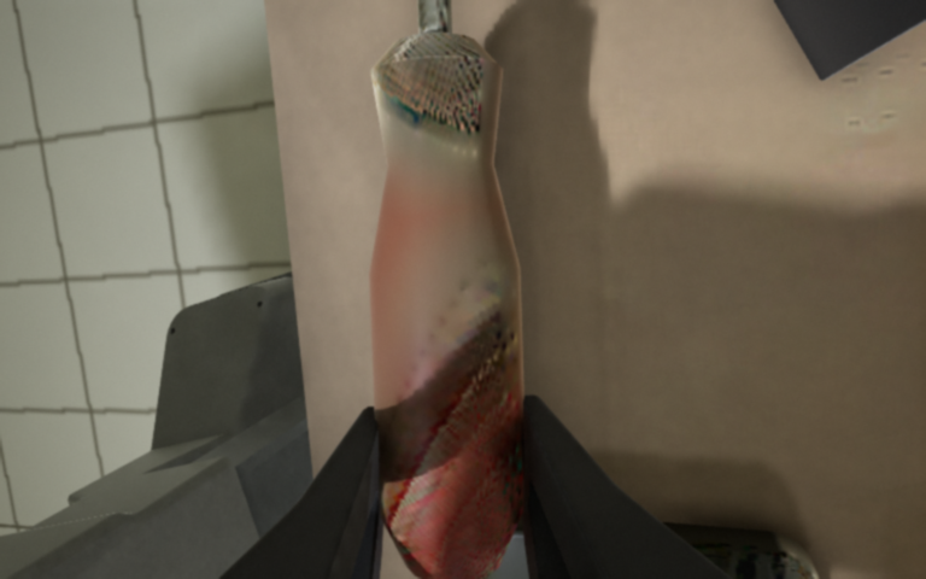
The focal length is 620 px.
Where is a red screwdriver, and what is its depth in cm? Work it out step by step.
Position in the image: (452, 304)
Edges: (370, 292), (520, 287)
Size in pixels = √((520 − 370)² + (292 − 287)²) = 150 px
Actual size ≈ 2.5 cm
Depth = focal length × actual size / size in pixels = 620 × 2.5 / 150 = 10.3 cm
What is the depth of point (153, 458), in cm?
88.3
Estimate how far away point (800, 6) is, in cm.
10.5
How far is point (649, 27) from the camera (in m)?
0.122
